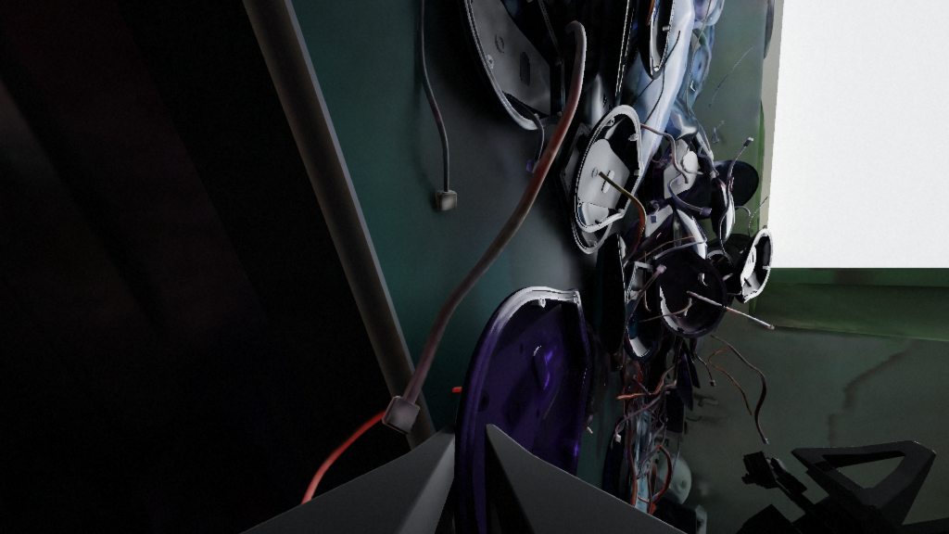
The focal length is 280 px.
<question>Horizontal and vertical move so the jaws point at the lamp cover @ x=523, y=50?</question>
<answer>33 mm right; 194 mm up</answer>
